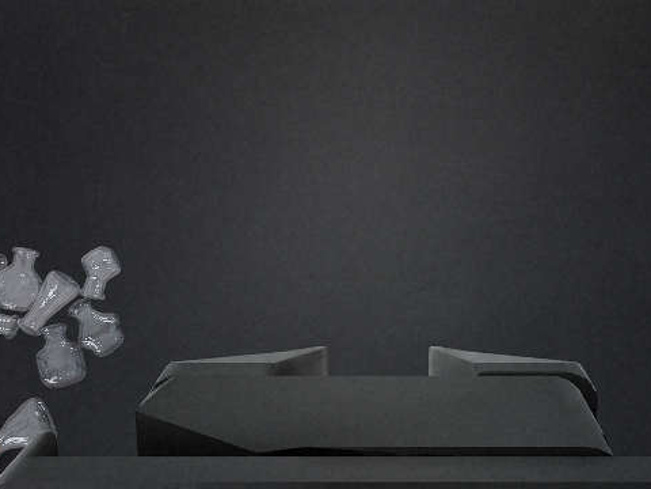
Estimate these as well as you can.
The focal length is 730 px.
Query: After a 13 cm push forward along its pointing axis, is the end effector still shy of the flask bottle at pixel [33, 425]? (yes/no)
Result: no
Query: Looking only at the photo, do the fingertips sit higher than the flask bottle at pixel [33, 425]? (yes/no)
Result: yes
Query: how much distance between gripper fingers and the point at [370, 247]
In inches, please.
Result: 4.5 in
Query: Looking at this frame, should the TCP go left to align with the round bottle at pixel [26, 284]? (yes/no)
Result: yes
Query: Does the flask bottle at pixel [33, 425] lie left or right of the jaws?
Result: left
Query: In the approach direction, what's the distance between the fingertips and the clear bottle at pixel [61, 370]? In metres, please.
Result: 0.083 m
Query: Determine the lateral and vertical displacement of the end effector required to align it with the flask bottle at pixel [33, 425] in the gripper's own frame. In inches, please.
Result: 5.4 in left, 2.4 in down
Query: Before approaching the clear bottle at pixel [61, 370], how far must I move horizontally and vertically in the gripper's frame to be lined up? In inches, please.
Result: 5.0 in left, 1.5 in down
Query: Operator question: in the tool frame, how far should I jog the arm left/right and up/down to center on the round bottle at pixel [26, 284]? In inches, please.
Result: 5.7 in left, 0.4 in down
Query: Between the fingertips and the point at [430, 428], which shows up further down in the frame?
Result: the point at [430, 428]
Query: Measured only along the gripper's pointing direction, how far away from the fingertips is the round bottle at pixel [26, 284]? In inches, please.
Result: 4.0 in
